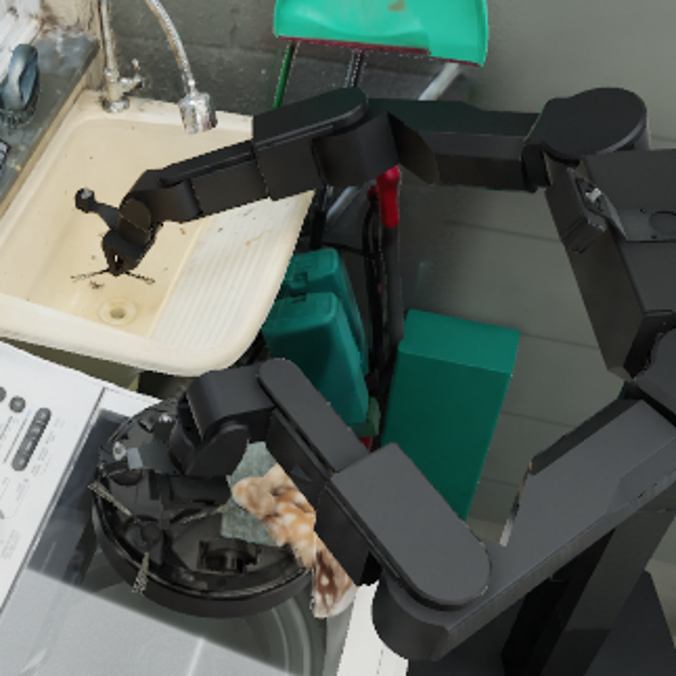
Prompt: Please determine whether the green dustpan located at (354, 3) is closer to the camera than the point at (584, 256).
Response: No

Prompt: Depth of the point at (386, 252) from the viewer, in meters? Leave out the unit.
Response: 2.0

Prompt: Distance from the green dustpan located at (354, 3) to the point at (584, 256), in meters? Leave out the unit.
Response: 0.6

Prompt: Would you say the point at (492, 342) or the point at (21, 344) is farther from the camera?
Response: point at (492, 342)

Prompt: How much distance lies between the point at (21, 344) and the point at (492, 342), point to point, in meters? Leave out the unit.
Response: 0.9

